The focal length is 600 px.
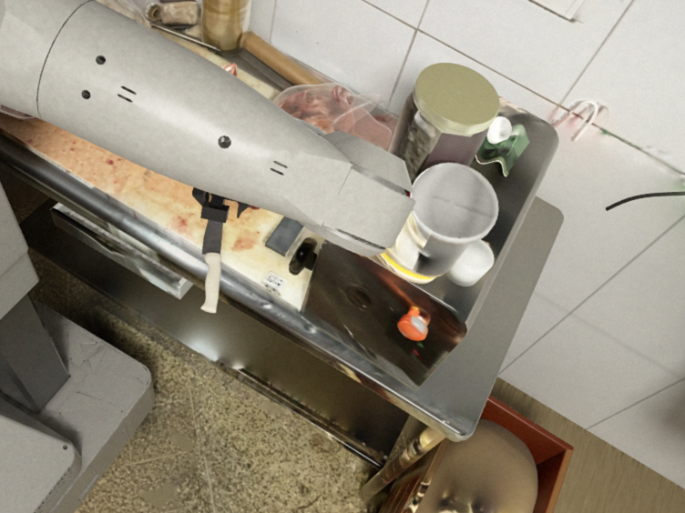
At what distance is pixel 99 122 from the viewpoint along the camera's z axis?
0.498 m

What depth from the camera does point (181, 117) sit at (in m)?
0.495

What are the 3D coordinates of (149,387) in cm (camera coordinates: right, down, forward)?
(-53.5, 36.6, 167.4)

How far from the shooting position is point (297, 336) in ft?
3.819

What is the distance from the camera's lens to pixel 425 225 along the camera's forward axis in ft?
2.499

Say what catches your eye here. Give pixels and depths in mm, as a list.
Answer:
- green wavy-edged container (498,150): 1039 mm
- long knife (213,261): 1166 mm
- long light-brown cylinder (276,58): 1483 mm
- grey sharpening stone (286,235): 1230 mm
- small white bucket (424,239): 785 mm

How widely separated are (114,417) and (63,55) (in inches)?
51.91

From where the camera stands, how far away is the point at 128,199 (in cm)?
121.6

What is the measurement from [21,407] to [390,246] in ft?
4.457

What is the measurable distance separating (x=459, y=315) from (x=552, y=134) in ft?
1.540

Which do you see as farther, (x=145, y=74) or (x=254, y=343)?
(x=254, y=343)

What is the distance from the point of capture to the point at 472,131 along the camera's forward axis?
32.43 inches

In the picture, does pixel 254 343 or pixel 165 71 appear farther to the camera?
pixel 254 343

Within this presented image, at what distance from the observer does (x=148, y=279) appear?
4.459 feet

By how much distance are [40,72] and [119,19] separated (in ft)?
0.258

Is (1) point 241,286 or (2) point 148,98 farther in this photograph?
(1) point 241,286

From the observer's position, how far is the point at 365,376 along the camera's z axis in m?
1.148

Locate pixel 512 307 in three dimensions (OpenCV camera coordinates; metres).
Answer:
(0.365, 0.111, 1.296)
